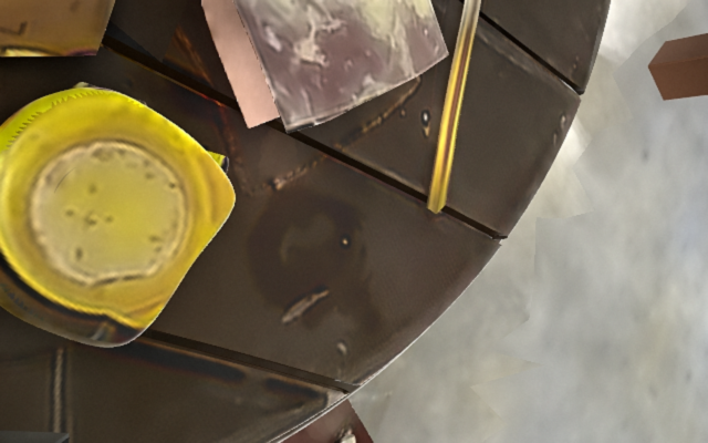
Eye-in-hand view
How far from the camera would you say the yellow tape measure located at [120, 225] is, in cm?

23

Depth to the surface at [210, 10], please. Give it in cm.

29

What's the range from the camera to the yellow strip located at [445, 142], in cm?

36

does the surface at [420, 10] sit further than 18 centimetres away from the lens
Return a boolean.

True

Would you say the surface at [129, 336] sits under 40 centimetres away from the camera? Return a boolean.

True

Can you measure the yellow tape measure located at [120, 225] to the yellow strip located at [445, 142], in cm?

19

